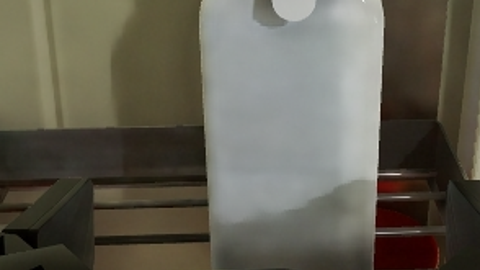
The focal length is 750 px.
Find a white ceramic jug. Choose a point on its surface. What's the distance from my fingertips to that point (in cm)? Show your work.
Where the fingertips would meet: pixel (273, 208), depth ≈ 17.6 cm
White ceramic jug: pixel (278, 189), depth ≈ 19.9 cm
Forward = object depth - fingertip depth = 19.9 - 17.6 = 2.3 cm
Right of the fingertips ≈ 0.1 cm
Down from the fingertips ≈ 0.0 cm
Distance = √(forward² + right² + down²) = √(2.3² + 0.1² + 0.0²) = 2.3 cm
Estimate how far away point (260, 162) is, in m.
0.196
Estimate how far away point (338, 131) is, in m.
0.193
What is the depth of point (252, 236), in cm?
20.4
